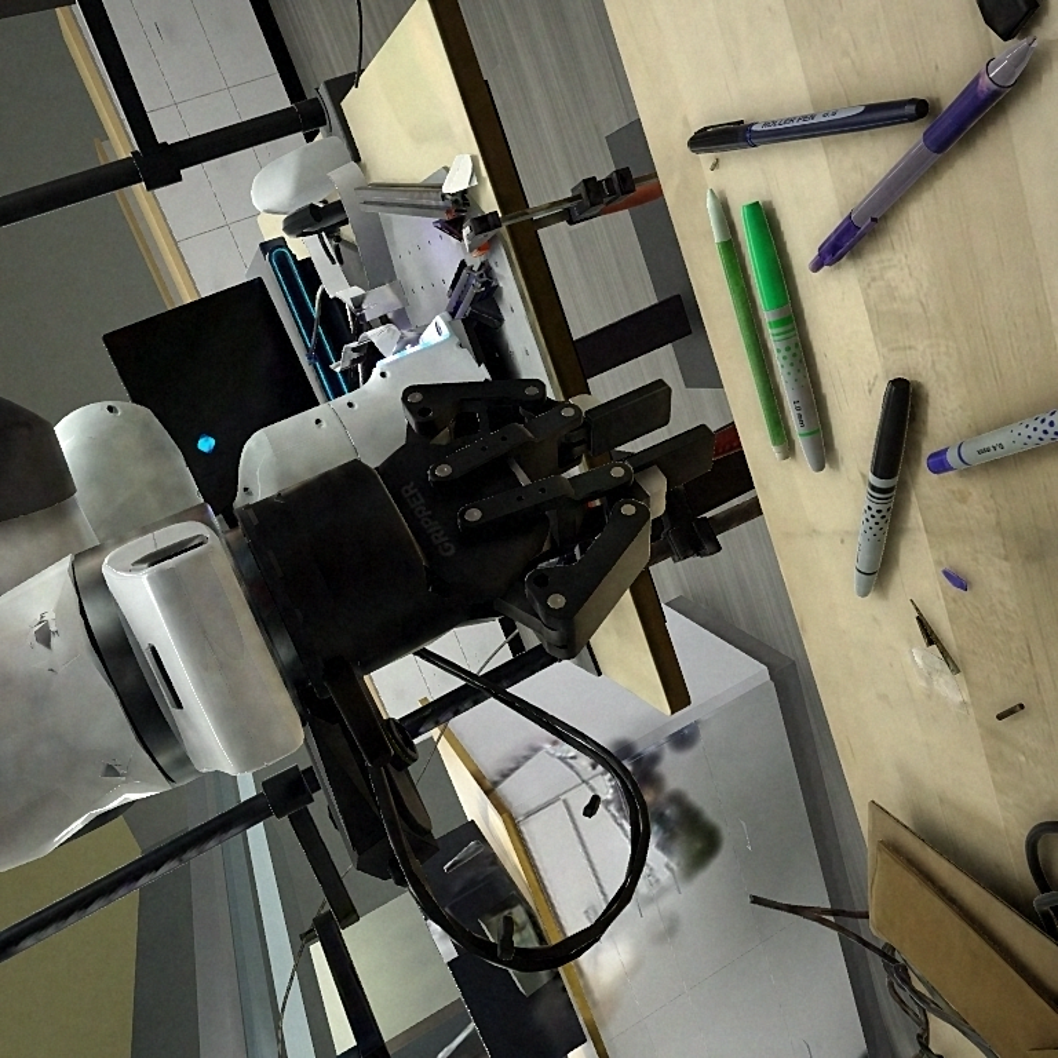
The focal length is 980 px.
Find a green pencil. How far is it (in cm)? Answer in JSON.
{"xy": [768, 394], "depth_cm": 51.0}
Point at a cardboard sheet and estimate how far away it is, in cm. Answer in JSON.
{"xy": [944, 941], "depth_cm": 53.0}
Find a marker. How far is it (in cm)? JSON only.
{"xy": [874, 499], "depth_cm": 45.4}
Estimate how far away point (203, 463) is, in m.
1.203
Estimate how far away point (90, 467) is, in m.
0.796
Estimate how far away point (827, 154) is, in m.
0.405
